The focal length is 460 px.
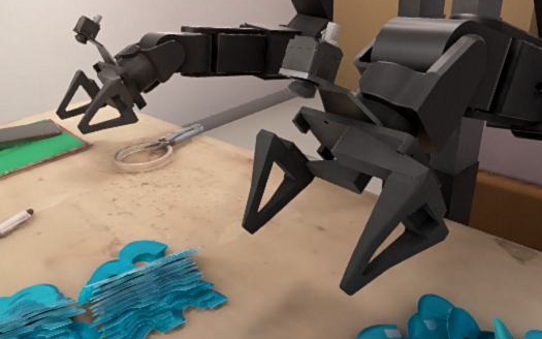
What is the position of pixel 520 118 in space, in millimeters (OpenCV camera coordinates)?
(226, -46, 444)

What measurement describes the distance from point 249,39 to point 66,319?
564 mm

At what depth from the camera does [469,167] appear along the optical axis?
2.778ft

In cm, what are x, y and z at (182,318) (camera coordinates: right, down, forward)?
(-7.2, 12.0, 36.1)

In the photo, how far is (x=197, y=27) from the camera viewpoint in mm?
727

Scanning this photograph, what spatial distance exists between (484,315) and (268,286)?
0.553ft

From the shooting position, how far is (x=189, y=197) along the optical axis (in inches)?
21.82

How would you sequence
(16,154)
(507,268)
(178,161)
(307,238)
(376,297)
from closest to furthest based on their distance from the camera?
(376,297) → (507,268) → (307,238) → (178,161) → (16,154)

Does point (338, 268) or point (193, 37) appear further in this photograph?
point (193, 37)

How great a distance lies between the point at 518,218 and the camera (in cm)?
139.9

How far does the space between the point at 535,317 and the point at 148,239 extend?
0.35 metres

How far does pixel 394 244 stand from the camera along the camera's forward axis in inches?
12.23

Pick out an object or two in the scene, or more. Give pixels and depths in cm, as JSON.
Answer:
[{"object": "scissors", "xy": [176, 140], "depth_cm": 69.3}, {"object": "white pen", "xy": [19, 221], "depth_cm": 51.1}]

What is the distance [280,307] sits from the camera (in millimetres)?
376

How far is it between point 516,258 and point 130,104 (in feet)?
1.61

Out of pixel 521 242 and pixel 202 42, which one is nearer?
pixel 202 42

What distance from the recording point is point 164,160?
25.37 inches

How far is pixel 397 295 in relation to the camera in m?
0.39
